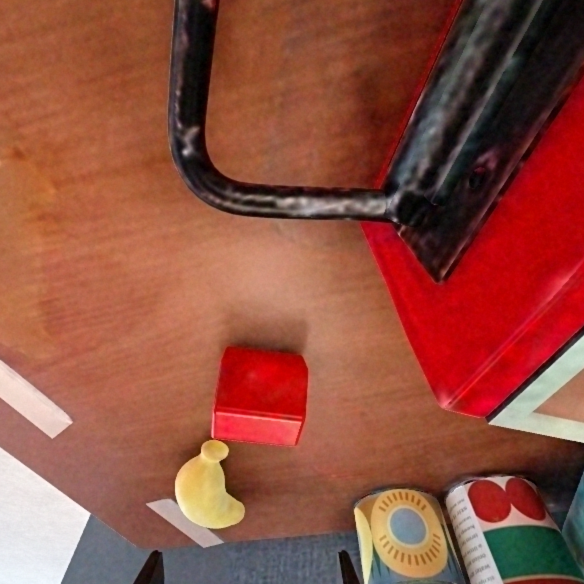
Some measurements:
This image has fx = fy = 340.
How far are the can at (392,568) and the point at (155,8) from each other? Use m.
Approximately 0.297 m.

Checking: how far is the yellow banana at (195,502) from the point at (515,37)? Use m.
Approximately 0.250 m.

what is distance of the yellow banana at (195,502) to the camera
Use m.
Approximately 0.210 m.

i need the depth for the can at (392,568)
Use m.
Approximately 0.215 m.

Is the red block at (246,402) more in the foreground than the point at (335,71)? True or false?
False.

